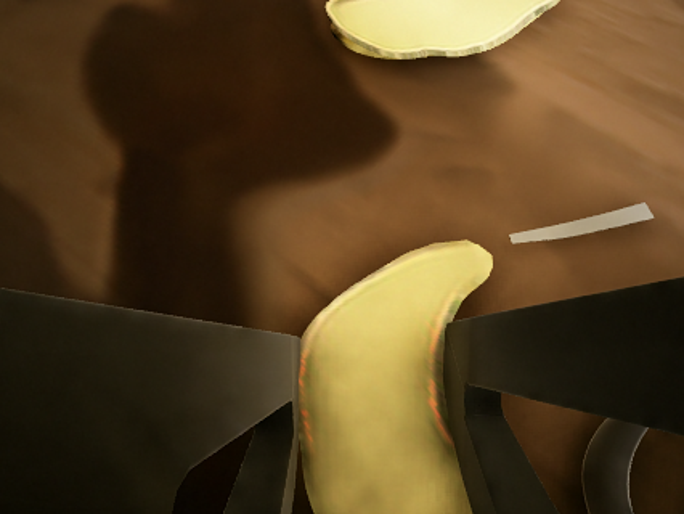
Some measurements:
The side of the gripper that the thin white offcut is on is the right.
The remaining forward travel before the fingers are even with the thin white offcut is 1.1 inches.
